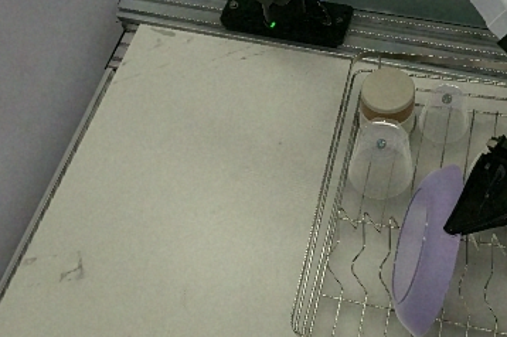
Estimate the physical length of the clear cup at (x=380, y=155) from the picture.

Approximately 10.9 cm

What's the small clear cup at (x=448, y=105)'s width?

Approximately 5.5 cm

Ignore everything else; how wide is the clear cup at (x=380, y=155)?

Approximately 7.1 cm

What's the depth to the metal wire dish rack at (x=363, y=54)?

Approximately 96.6 cm

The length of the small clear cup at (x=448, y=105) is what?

Approximately 8.5 cm

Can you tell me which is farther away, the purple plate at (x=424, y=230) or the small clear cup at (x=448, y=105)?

The small clear cup

